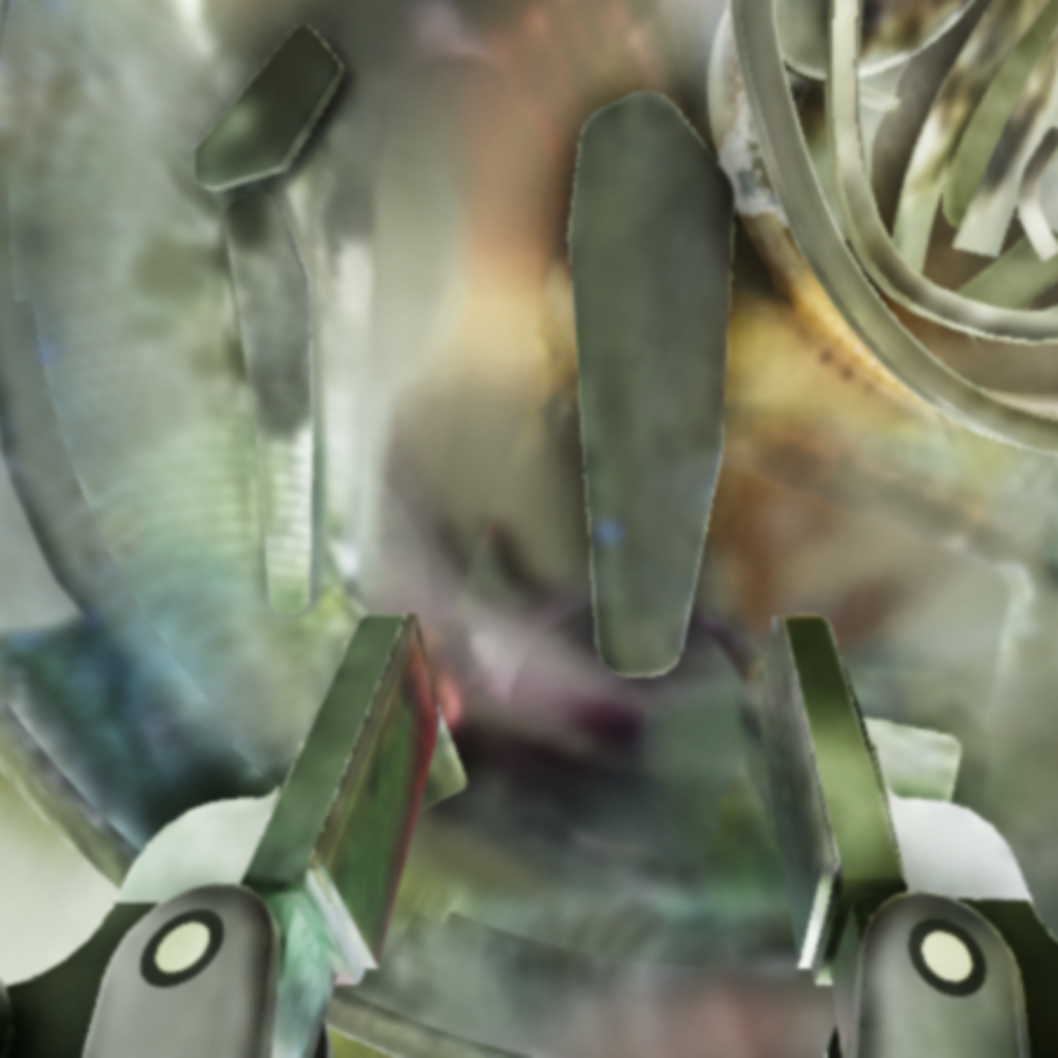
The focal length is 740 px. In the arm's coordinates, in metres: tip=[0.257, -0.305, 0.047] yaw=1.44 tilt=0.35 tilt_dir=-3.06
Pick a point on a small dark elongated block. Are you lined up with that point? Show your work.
Small dark elongated block: at (245, 144)
Spot straight below the gripper: (620, 567)
Offset right in the picture ≈ -0.065 m
Offset up in the picture ≈ 0.075 m
Picture right, in the arm's axes = (cos(yaw), sin(yaw)) = (cos(1.44), sin(1.44)) = (0.130, 0.991)
Picture up, in the arm's axes = (-sin(yaw), cos(yaw)) = (-0.991, 0.130)
Move = offset right × picture right + offset up × picture up = -0.065 × (0.130, 0.991) + 0.075 × (-0.991, 0.130) = (-0.083, -0.055) m
Target = tip + move = (0.257, -0.305) + (-0.083, -0.055) = (0.174, -0.360) m
Distance to move = √((-0.083)² + (-0.055)²) = 0.100 m
Lined up (within 0.02 m)? 0.100 ≥ 0.02, so no
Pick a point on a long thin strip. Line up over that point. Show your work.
Long thin strip: at (290, 466)
Spot straight below the gripper: (620, 567)
Offset right in the picture ≈ -0.065 m
Offset up in the picture ≈ 0.017 m
Picture right, in the arm's axes = (cos(yaw), sin(yaw)) = (cos(1.44), sin(1.44)) = (0.130, 0.991)
Picture up, in the arm's axes = (-sin(yaw), cos(yaw)) = (-0.991, 0.130)
Move = offset right × picture right + offset up × picture up = -0.065 × (0.130, 0.991) + 0.017 × (-0.991, 0.130) = (-0.025, -0.062) m
Target = tip + move = (0.257, -0.305) + (-0.025, -0.062) = (0.232, -0.367) m
Distance to move = √((-0.025)² + (-0.062)²) = 0.067 m
Lined up before the move (within 0.02 m)? 0.067 ≥ 0.02, so no
